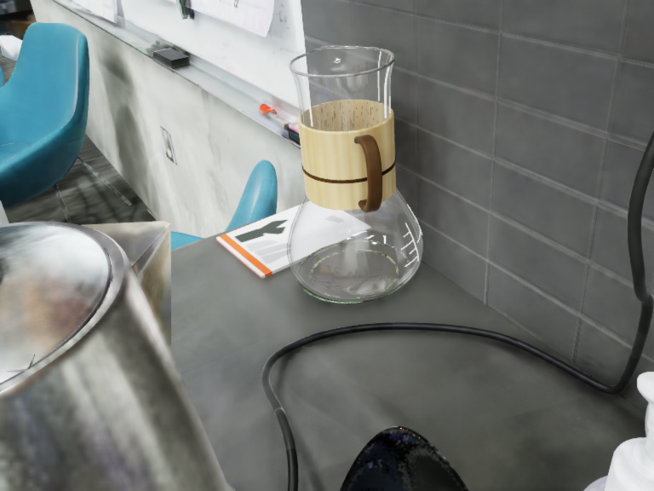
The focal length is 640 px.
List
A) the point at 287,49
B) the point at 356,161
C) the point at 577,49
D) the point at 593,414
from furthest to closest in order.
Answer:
the point at 287,49 → the point at 356,161 → the point at 593,414 → the point at 577,49

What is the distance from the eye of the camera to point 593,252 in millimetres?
446

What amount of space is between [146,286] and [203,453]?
0.074 metres

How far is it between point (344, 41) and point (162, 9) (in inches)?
44.86

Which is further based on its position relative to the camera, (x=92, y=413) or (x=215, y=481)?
(x=215, y=481)

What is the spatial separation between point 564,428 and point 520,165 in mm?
192

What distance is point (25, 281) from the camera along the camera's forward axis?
0.215 m

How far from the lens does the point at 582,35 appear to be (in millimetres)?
396

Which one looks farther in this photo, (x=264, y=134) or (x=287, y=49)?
(x=264, y=134)

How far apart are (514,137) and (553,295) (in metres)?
0.126

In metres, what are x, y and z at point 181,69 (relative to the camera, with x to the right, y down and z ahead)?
(-0.338, -0.409, 1.485)

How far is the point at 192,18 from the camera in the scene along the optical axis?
144.4 centimetres

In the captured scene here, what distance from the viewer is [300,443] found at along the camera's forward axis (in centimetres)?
45.7

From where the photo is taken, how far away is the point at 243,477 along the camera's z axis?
435 millimetres

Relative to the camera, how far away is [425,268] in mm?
636

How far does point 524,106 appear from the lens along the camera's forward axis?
0.457 m

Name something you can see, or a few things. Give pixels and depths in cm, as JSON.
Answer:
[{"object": "black board rubber", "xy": [174, 59], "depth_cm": 149.2}, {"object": "glass coffee maker", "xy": [354, 162], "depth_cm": 53.1}, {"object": "board pen", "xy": [272, 114], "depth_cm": 113.6}, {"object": "power cord", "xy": [286, 431], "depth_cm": 40.6}]

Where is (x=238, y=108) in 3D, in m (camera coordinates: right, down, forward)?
(-0.169, -0.260, 1.213)
